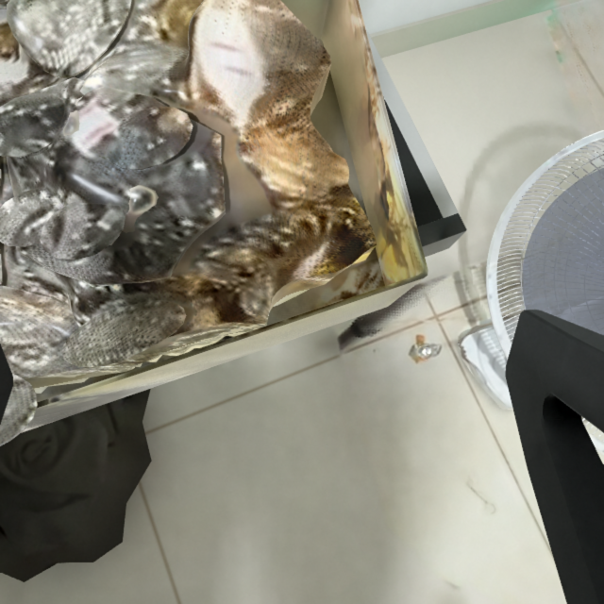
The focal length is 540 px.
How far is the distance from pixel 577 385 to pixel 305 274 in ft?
0.505

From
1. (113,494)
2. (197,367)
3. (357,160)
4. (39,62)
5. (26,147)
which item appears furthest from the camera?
(113,494)

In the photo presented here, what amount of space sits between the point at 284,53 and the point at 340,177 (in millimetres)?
57

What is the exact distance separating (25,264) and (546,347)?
17.8 centimetres

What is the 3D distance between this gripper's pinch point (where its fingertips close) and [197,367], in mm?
165

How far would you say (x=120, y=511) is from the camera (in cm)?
88.2

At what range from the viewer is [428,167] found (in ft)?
1.033

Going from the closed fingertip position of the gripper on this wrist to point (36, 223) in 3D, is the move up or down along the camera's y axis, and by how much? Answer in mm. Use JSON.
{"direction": "up", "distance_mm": 33}

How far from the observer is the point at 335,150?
0.309m

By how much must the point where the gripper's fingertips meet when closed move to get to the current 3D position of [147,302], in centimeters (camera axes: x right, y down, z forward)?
(-5.0, -0.8, 11.1)

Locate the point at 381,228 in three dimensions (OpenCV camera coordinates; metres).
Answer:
(0.041, -0.038, 0.281)

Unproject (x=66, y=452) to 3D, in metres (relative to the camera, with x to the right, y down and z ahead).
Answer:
(-0.372, 0.238, 0.858)

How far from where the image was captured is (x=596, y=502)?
0.075 metres

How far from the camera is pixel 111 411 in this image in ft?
2.981

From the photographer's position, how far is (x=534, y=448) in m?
0.084

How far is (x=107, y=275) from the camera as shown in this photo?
19.1 cm

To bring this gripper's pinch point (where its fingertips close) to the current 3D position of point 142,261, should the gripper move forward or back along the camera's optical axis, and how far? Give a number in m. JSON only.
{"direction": "forward", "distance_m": 0.095}

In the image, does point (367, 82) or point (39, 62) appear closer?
point (39, 62)

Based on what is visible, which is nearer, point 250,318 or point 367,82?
point 250,318

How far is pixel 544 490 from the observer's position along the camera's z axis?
82mm

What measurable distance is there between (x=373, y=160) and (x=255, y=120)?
0.087 meters

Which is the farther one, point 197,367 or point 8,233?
point 197,367

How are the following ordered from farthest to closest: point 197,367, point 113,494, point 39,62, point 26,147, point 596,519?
point 113,494 > point 197,367 > point 39,62 > point 26,147 > point 596,519

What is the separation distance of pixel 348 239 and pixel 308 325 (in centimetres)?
4.3

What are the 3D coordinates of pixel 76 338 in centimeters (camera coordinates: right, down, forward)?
(-8.3, 1.3, 20.1)

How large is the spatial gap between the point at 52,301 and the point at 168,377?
2.52 inches

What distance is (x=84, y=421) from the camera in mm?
886
